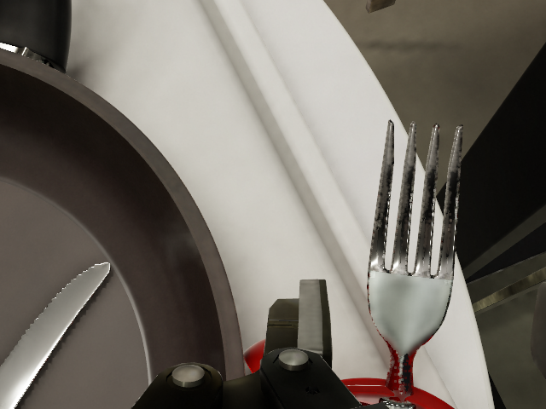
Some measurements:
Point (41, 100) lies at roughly 28.4 cm from the camera.
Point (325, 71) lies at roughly 33.9 cm from the camera.
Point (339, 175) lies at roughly 32.1 cm from the camera.
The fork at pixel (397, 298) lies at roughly 19.0 cm from the camera.
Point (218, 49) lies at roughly 33.6 cm from the camera.
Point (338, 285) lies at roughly 29.8 cm from the camera.
